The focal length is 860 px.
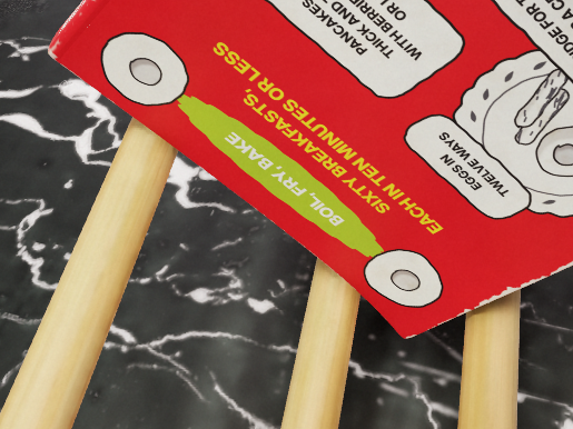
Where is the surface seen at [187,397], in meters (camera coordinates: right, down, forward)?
(-0.032, 0.059, 0.279)

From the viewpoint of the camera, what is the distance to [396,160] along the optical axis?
21.0 centimetres

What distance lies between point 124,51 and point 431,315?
11.1 cm

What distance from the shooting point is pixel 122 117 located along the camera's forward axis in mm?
369

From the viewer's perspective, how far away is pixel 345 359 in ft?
0.773

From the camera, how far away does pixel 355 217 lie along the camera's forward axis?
22.8 centimetres

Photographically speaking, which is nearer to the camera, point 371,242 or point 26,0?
point 371,242

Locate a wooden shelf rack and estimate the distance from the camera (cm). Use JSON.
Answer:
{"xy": [85, 292], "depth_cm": 19.3}

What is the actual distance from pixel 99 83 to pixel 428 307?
0.356ft

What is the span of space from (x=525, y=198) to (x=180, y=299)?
14.0cm

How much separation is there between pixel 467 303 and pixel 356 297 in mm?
32

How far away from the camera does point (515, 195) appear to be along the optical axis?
20.7cm

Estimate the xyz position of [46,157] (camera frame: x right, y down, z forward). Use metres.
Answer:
(-0.100, -0.024, 0.358)

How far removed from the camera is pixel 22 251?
32.6 centimetres

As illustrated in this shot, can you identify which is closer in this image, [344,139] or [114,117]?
[344,139]

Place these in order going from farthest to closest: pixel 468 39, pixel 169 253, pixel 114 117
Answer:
pixel 114 117
pixel 169 253
pixel 468 39

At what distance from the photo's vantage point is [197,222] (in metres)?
0.326

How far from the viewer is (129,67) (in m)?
0.209
